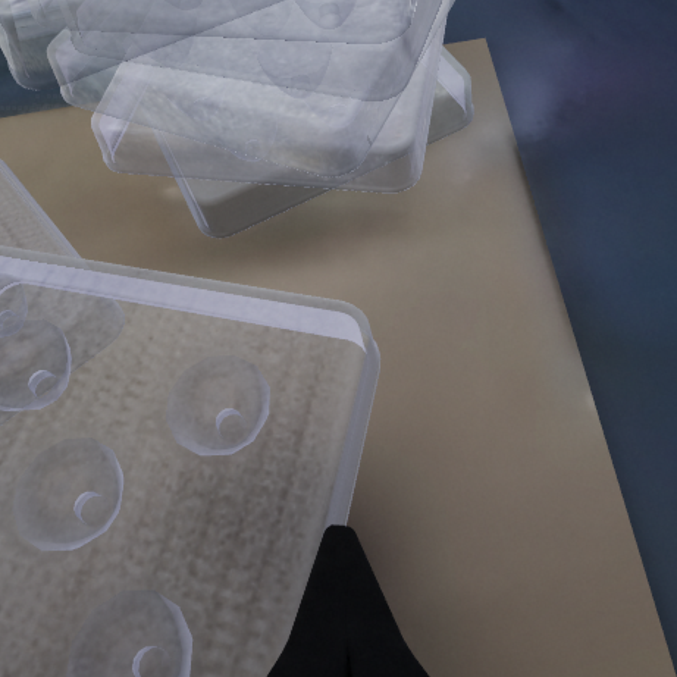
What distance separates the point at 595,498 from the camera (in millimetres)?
174

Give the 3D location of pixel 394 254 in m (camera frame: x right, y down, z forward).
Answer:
(0.017, -0.026, 0.213)

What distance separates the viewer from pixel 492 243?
0.691 feet

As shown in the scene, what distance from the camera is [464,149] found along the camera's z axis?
0.753ft

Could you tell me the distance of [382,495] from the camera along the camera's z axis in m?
0.18

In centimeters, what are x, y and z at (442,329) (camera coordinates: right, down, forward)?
(2.9, -0.3, 19.9)

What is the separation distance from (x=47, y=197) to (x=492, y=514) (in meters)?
0.18

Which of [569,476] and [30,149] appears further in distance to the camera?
[30,149]

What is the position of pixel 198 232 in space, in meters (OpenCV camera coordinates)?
(-0.046, -0.035, 0.225)

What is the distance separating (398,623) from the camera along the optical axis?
0.17 metres

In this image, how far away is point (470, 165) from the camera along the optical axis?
0.741 ft

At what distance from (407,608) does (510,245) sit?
105 millimetres

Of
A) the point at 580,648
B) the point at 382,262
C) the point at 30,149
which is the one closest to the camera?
the point at 580,648

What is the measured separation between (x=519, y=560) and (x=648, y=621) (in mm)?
28

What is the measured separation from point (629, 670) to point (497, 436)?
5.5 cm

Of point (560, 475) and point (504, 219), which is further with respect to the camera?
point (504, 219)

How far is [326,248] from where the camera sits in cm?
21.6

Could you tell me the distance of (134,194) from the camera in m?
0.24

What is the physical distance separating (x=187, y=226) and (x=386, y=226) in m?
0.07

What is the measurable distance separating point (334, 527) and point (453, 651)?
57 mm

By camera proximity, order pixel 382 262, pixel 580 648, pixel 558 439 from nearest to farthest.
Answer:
pixel 580 648 → pixel 558 439 → pixel 382 262

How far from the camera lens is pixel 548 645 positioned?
16.1 cm

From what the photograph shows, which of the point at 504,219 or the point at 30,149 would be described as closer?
the point at 504,219
